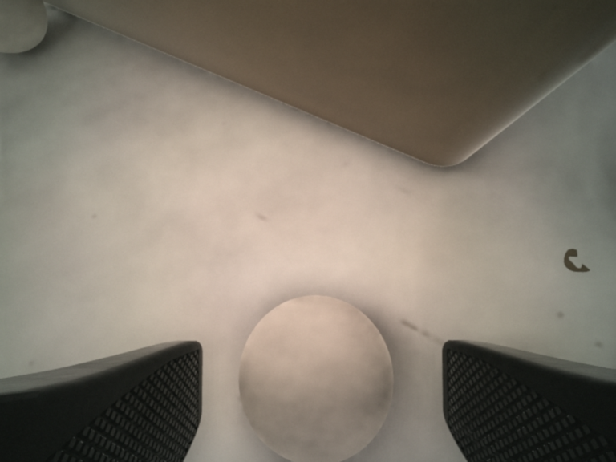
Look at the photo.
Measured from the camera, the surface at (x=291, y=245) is 12 centimetres away.
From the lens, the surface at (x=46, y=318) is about 11 centimetres away.
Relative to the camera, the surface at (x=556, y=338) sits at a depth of 11 centimetres.
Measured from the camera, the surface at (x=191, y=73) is 16 centimetres away.
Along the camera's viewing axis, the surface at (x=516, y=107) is 9 centimetres out.
